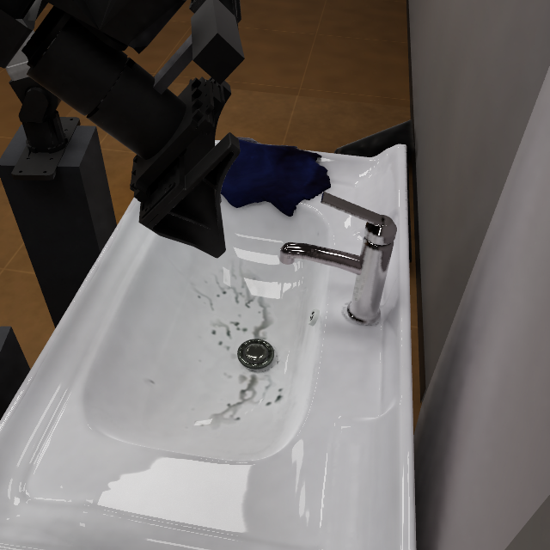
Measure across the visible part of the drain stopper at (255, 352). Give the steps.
True size ≈ 3.4 cm
Edges: (245, 352), (267, 352)
Apparent size = 267 - 245 = 22 px
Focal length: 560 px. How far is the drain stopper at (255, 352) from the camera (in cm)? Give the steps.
Distance from the camera = focal length · true size / apparent size = 560 · 3.4 / 22 = 86.5 cm
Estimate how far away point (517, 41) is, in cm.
108.5
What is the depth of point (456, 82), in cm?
167.0
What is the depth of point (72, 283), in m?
1.14
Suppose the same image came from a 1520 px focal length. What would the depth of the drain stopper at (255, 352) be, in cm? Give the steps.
Distance from the camera = focal length · true size / apparent size = 1520 · 3.4 / 22 = 234.9 cm
